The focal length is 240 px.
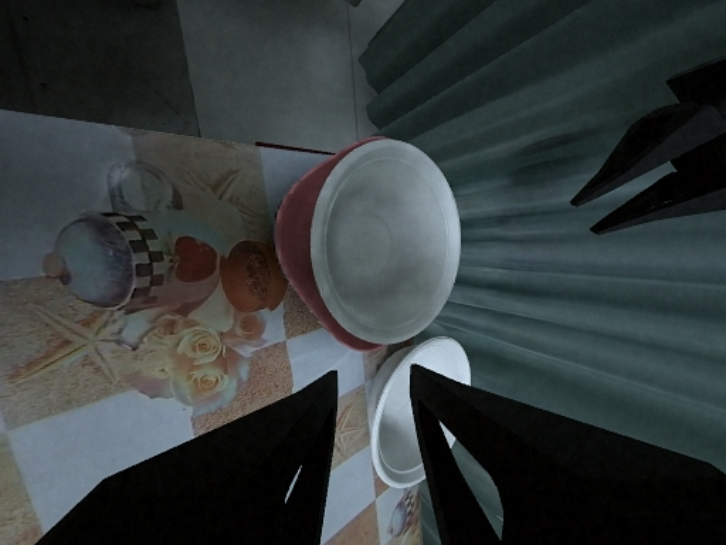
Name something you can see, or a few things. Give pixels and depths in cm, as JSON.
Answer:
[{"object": "white bowl", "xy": [360, 266], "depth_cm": 19.5}]

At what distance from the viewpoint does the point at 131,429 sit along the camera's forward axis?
5.26 inches

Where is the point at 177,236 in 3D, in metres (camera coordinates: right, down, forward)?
(-0.107, -0.021, 0.137)

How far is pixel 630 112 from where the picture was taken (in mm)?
368

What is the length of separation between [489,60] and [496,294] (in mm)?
525

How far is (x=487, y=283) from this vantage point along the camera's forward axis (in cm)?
55.7

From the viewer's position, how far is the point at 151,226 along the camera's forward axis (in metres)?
0.130

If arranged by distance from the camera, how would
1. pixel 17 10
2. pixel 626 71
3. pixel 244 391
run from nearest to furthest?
pixel 244 391 → pixel 17 10 → pixel 626 71

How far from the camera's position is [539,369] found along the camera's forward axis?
552 millimetres

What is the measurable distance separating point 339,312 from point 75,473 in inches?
6.15

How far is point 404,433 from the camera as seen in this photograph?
0.255m

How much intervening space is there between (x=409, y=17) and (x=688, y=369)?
92.3 cm

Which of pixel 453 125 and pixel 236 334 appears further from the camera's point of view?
pixel 453 125

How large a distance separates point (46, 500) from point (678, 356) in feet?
2.225

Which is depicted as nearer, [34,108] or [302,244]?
[302,244]

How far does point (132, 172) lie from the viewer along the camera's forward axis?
0.124 metres

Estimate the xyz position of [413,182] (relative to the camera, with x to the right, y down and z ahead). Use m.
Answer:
(0.039, -0.070, 0.186)

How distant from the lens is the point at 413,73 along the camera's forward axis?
0.640 m
